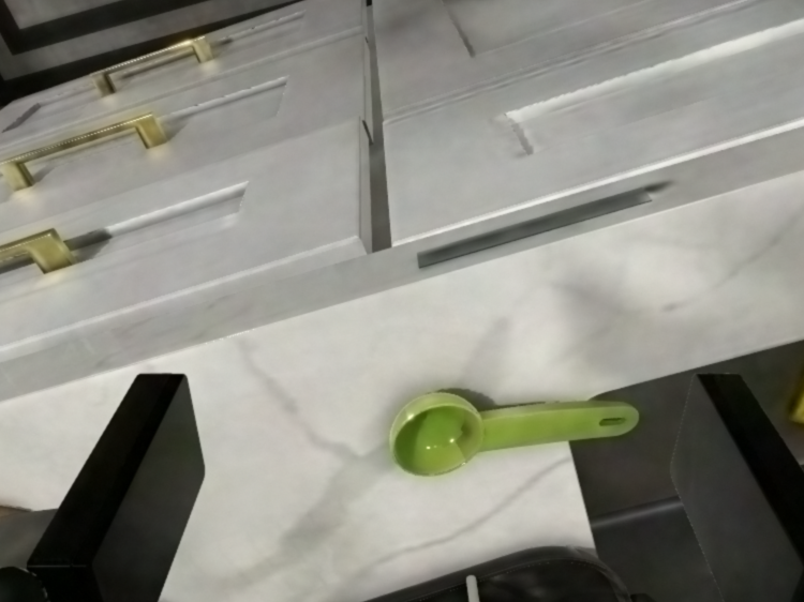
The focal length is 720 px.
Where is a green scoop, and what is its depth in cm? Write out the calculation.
Pixel: (449, 431)
Endpoints: (390, 444), (587, 400)
Span in pixels = √((587 − 390)² + (444 − 400)²) = 202 px
True span ≈ 9.2 cm
Distance = focal length × true span / span in pixels = 720 × 9.2 / 202 = 32.8 cm
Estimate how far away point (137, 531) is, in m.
0.091
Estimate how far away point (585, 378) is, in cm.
32.2
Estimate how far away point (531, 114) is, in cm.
44.8
